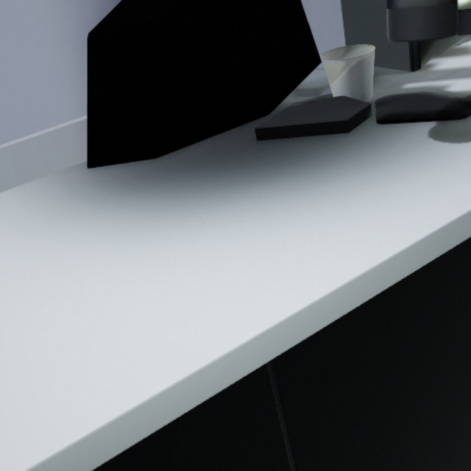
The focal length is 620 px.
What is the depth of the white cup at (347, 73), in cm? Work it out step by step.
Actual size: about 7.7 cm
Opposite edges: (326, 73), (373, 73)
Size in pixels = 373 - 326 = 47 px
Distance from the camera = focal length * actual size / size in pixels = 620 * 7.7 / 47 = 101.6 cm
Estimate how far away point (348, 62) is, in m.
0.97
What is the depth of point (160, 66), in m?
0.90
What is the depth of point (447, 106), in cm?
90.9
